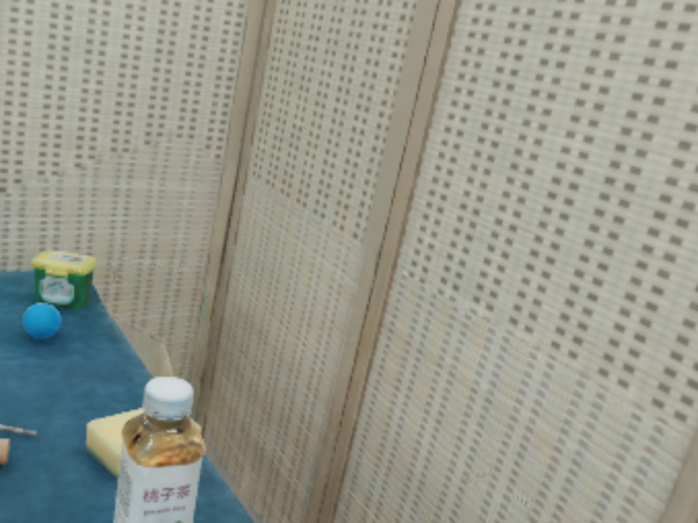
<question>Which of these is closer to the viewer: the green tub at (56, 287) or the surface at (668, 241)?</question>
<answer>the surface at (668, 241)</answer>
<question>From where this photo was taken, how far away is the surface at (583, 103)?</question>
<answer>about 0.757 m</answer>
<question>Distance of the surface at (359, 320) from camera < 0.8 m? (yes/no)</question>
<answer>no</answer>
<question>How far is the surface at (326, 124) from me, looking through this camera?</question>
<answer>about 1.149 m</answer>
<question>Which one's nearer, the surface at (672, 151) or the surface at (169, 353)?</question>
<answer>the surface at (672, 151)</answer>
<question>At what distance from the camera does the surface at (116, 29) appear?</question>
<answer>about 1.195 m</answer>
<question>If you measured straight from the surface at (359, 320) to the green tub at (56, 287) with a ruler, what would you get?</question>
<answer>about 0.463 m</answer>
